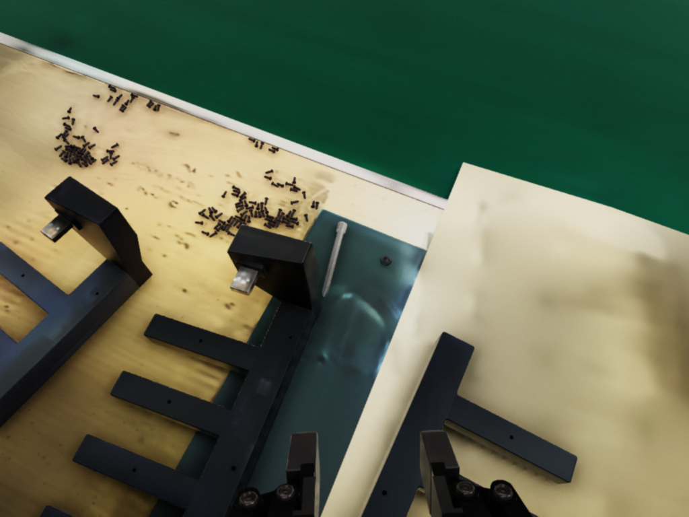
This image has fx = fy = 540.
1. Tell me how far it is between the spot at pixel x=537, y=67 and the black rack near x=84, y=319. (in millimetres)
424 mm
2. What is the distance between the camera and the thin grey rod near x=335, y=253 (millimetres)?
383 mm
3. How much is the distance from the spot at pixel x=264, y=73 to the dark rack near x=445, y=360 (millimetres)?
304 mm
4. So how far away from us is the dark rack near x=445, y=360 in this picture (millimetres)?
328 mm
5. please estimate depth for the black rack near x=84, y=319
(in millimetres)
343 mm
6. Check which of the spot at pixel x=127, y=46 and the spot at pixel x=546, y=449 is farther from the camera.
The spot at pixel x=127, y=46
